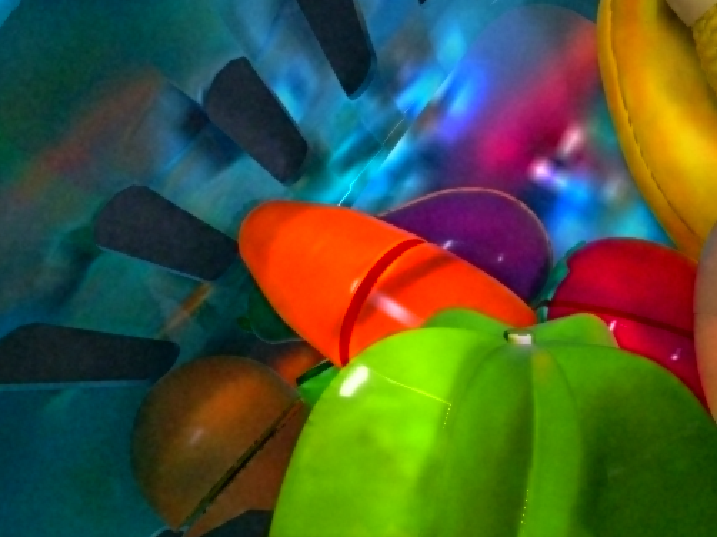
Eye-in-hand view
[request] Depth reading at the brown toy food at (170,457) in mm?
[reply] 190 millimeters.
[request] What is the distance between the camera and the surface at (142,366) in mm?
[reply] 238 millimeters.
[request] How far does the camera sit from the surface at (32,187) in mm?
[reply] 137 millimeters.
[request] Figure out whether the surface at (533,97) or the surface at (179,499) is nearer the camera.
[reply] The surface at (179,499).
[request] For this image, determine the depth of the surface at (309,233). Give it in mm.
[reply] 183 millimeters.
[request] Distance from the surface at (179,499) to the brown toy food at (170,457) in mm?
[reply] 10 millimeters.
